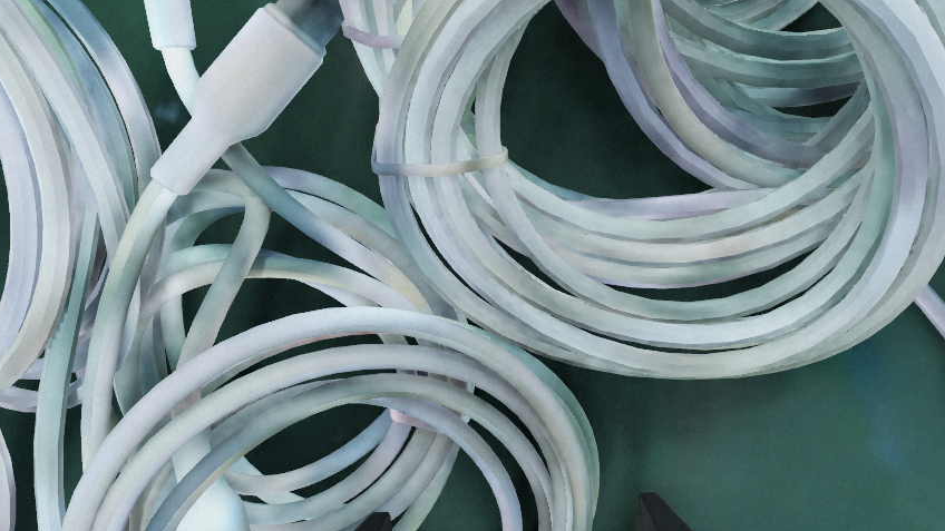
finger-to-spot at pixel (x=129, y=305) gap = 71 mm
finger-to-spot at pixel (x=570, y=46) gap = 87 mm
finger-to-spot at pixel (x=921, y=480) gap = 76 mm
